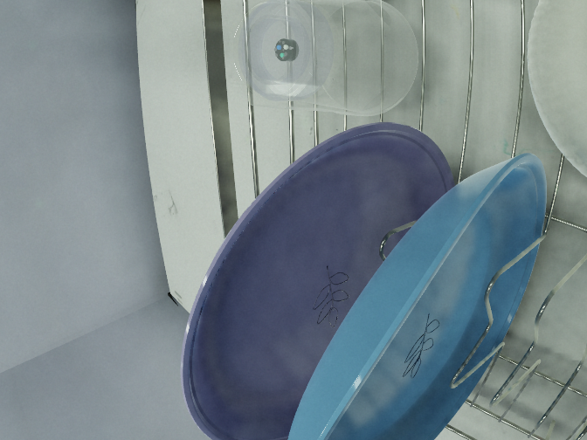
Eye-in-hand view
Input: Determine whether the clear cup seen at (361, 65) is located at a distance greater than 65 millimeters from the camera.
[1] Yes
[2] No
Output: [1] Yes
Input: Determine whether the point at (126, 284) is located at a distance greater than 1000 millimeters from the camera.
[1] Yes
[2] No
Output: [2] No
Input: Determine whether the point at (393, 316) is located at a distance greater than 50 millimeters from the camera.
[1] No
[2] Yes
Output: [2] Yes
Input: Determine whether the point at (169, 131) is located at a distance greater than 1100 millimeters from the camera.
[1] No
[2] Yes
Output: [1] No
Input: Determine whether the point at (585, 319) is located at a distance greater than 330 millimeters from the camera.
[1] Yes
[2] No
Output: [2] No
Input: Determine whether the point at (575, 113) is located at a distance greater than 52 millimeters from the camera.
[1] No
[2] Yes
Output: [2] Yes
